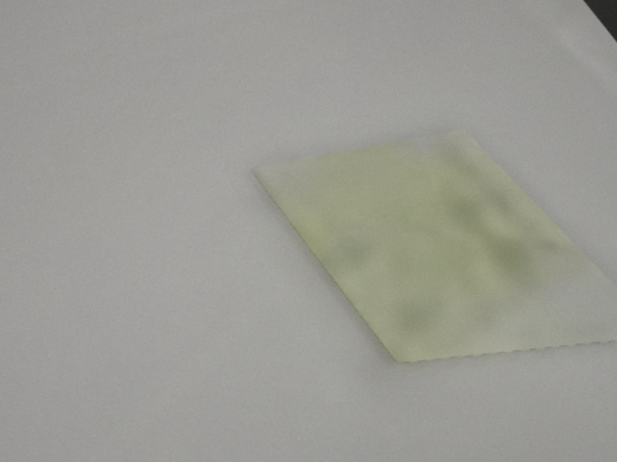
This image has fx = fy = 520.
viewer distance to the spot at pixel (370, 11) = 0.235 m
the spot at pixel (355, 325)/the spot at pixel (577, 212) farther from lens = the spot at pixel (577, 212)
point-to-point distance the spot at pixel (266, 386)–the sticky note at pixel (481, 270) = 0.066 m
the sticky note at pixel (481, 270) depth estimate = 0.142 m
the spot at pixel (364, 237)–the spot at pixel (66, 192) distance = 0.091 m
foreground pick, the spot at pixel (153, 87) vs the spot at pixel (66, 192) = the spot at pixel (66, 192)
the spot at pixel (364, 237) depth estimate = 0.149 m
